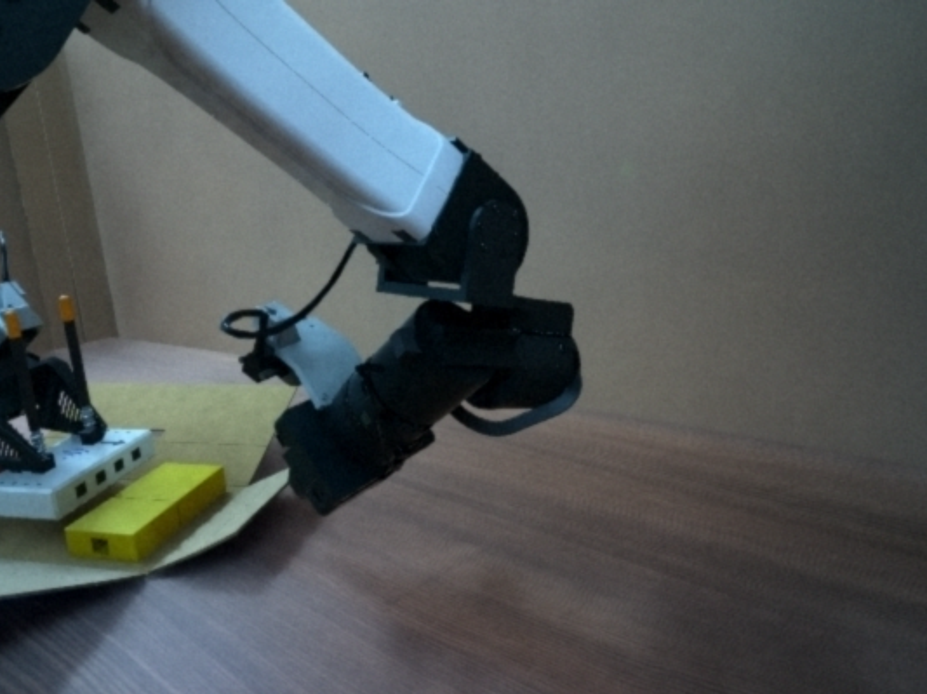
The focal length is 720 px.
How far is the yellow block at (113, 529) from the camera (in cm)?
52.8
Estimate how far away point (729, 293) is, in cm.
66.2
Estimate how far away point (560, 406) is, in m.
0.449
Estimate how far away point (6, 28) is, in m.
0.233
